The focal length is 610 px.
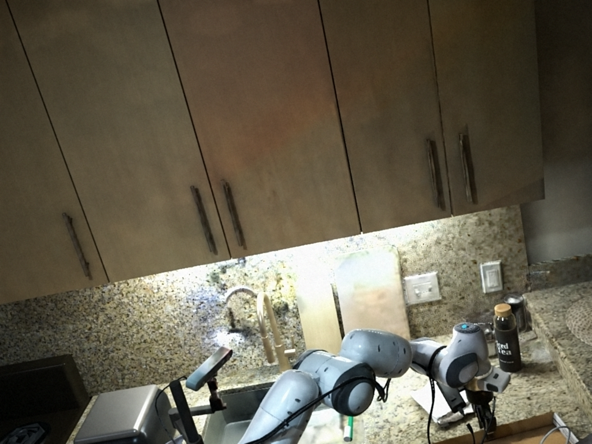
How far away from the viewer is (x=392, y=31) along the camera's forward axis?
1.61 metres

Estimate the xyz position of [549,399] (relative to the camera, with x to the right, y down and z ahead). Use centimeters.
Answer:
(76.6, 53.5, 182.9)

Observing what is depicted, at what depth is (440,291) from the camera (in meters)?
2.21

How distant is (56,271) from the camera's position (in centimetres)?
190.2

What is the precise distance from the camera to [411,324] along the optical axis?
7.418ft

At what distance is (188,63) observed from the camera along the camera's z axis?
166.3cm

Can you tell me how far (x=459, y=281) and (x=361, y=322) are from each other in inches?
15.24

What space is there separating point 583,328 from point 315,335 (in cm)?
90.2

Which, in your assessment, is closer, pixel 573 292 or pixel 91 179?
pixel 91 179

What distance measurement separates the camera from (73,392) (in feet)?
7.62

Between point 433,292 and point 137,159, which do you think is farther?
point 433,292

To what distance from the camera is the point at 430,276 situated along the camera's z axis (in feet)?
7.14

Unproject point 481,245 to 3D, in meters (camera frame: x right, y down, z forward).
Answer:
(0.657, 0.085, 2.140)

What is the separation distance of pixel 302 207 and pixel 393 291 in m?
0.58

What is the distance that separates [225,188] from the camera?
174.9 centimetres

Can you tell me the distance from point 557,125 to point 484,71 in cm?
51.4

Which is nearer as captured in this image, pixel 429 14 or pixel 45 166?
pixel 429 14
